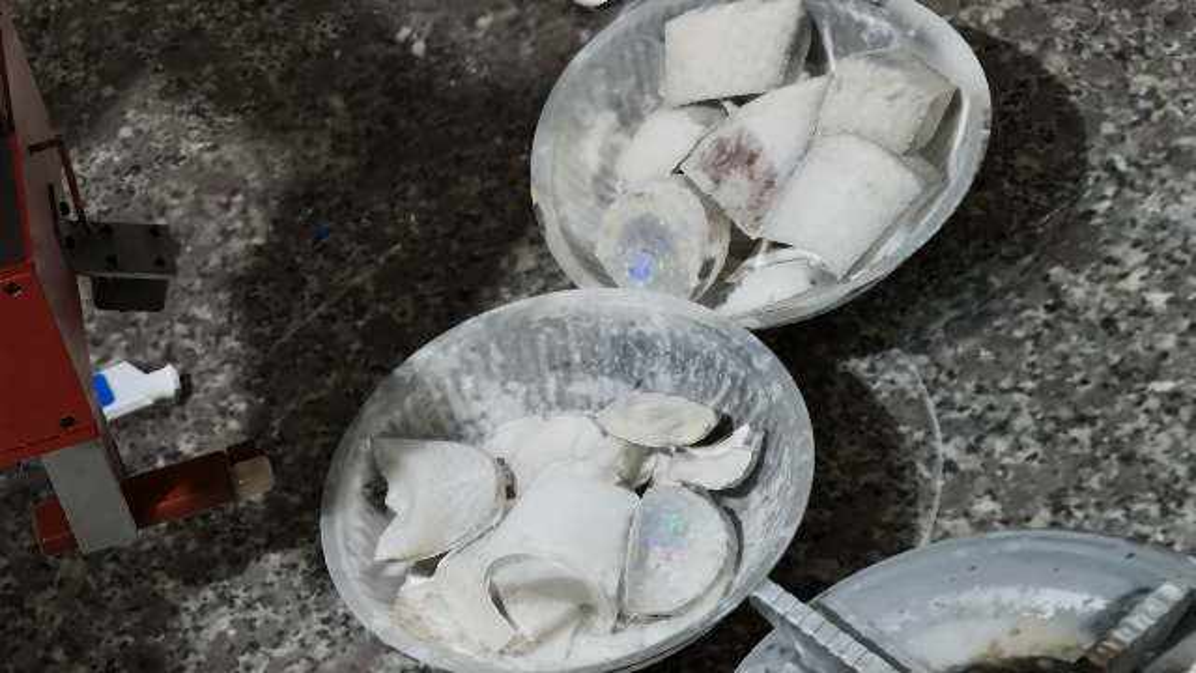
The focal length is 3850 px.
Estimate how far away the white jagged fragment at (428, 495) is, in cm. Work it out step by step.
True span ≈ 4.3 cm
Edge pixels: (385, 498), (506, 492)
Span in pixels = sqrt((506 - 385)^2 + (498 - 492)^2) = 121 px
Distance from the camera = focal length * true span / span in pixels = 3850 * 4.3 / 121 = 136.8 cm
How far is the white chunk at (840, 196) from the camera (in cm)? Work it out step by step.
True span ≈ 4.5 cm
Edge pixels: (798, 166), (894, 235)
Span in pixels = sqrt((894 - 798)^2 + (235 - 166)^2) = 118 px
Distance from the camera = focal length * true span / span in pixels = 3850 * 4.5 / 118 = 146.8 cm
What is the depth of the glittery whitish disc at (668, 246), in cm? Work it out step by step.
True span ≈ 4.8 cm
Edge pixels: (620, 198), (710, 287)
Span in pixels = sqrt((710 - 620)^2 + (287 - 198)^2) = 127 px
Distance from the camera = focal length * true span / span in pixels = 3850 * 4.8 / 127 = 145.5 cm
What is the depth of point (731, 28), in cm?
145.6
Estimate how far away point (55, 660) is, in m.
1.390
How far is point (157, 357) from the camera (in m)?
1.480
